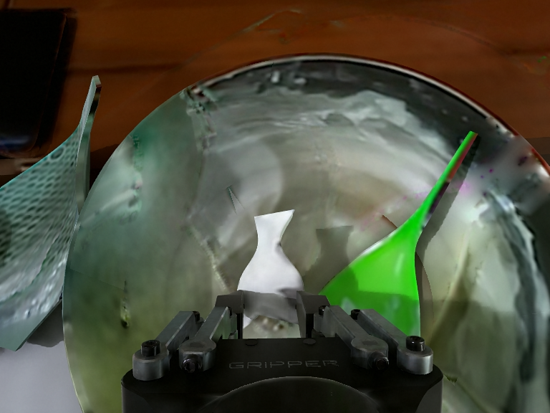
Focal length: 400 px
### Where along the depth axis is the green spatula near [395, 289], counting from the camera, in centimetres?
28.0 cm

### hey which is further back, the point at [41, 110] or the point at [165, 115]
the point at [41, 110]

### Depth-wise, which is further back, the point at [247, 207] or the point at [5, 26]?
the point at [5, 26]

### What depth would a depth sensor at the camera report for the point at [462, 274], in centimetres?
28.3 cm

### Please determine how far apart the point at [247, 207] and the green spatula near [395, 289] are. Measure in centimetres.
12.2 cm

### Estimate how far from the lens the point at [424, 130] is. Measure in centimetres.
28.3 cm

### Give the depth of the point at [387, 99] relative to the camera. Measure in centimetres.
28.2 cm

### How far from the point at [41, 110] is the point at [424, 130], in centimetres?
31.3 cm

